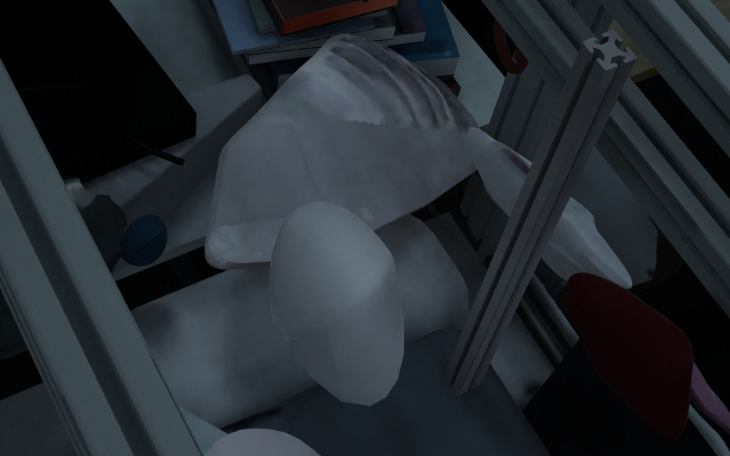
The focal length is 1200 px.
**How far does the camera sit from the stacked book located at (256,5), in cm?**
Approximately 130.9 centimetres.

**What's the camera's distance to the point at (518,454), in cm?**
Approximately 112.9 centimetres.

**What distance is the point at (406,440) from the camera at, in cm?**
Approximately 111.9 centimetres.

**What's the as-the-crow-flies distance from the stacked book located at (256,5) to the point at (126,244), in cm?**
Approximately 33.4 centimetres.

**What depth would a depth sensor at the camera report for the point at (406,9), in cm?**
Approximately 139.6 centimetres.

